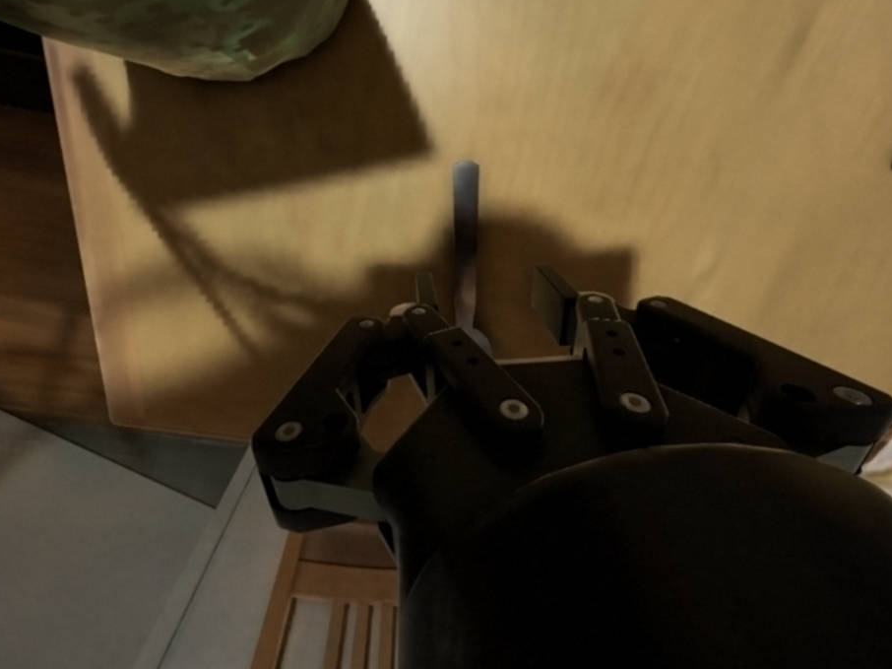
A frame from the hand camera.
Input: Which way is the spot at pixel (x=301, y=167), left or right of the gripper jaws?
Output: Easy: left.
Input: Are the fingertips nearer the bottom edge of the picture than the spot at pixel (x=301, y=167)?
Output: Yes.
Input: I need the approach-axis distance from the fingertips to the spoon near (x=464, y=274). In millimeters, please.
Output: 22 millimeters from the fingertips.
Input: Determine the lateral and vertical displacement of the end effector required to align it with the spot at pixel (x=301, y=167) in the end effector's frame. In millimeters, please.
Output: Go 89 millimeters to the left and 52 millimeters up.
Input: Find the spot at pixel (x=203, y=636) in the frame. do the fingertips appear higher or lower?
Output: The fingertips are higher in the frame.
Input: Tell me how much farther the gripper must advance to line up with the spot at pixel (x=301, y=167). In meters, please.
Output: Roughly 0.033 meters.
